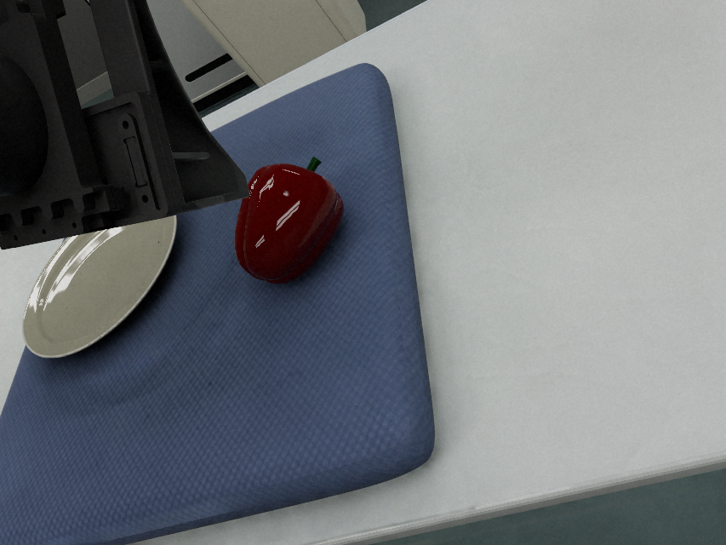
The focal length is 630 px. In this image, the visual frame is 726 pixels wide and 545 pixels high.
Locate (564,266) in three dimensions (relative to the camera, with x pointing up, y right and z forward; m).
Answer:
(0.004, 0.140, 0.441)

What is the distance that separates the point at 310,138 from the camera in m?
0.601

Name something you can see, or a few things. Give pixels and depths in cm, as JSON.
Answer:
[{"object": "red pepper", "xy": [285, 226], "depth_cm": 45.0}]

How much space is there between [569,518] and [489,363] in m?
0.743

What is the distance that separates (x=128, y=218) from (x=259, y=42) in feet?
4.916

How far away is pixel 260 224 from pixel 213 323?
109 mm

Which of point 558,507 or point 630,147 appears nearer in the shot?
point 630,147

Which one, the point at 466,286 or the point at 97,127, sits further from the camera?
the point at 466,286

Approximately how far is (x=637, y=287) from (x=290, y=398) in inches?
9.40

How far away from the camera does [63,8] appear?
0.247m

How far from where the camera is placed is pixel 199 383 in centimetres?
48.1

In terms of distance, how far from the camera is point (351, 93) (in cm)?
61.3

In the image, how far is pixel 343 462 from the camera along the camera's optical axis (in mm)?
390

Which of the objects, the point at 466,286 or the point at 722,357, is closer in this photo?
the point at 722,357

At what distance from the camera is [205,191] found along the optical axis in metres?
0.299

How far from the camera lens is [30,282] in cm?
81.0

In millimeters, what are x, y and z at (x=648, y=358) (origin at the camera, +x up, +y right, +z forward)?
(-51, 170, 377)

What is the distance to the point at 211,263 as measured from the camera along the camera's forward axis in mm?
562
